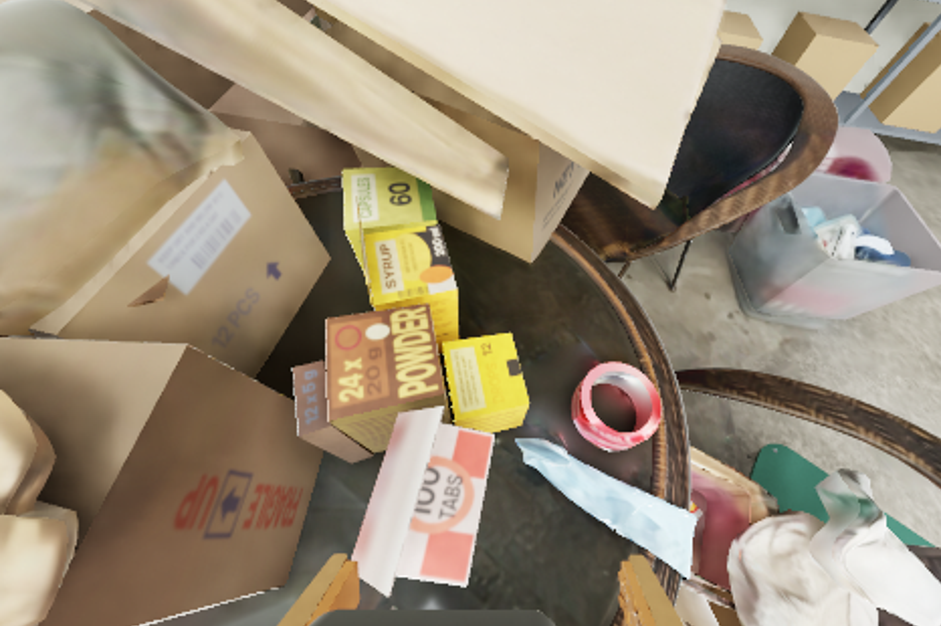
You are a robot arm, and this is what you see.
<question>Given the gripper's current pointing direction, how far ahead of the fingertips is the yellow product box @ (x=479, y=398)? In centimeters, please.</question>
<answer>27.0 cm</answer>
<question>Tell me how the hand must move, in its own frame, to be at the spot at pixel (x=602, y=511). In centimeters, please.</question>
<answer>Right 10.2 cm, down 16.9 cm, forward 27.2 cm</answer>
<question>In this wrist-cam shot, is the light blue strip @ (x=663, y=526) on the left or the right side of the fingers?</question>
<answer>Right</answer>
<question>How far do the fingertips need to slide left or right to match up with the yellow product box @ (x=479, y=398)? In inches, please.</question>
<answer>Left 1.2 in</answer>
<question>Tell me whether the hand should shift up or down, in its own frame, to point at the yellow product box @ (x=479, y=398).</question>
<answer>Down</answer>
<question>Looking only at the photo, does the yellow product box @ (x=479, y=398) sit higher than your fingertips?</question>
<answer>Yes</answer>
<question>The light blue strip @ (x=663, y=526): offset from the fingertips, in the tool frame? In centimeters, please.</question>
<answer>Right 16.8 cm, down 18.5 cm, forward 27.1 cm</answer>
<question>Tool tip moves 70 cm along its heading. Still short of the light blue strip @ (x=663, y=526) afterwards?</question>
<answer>No</answer>
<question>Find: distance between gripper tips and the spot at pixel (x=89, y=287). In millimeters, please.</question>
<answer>363 mm</answer>
